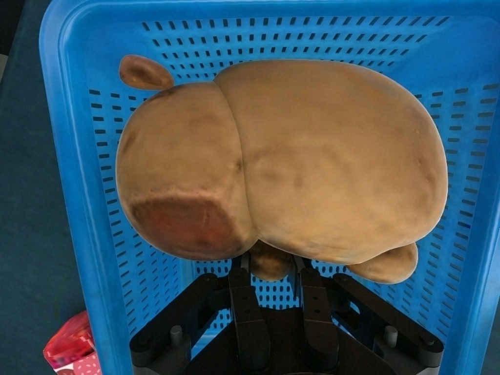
### the brown capybara plush at [263, 149], width
A. 4.6 cm
B. 17.9 cm
C. 2.3 cm
D. 9.1 cm
B

### What's the range from the camera to the brown capybara plush at [263, 149]?
A. 12.3 cm
B. 21.7 cm
A

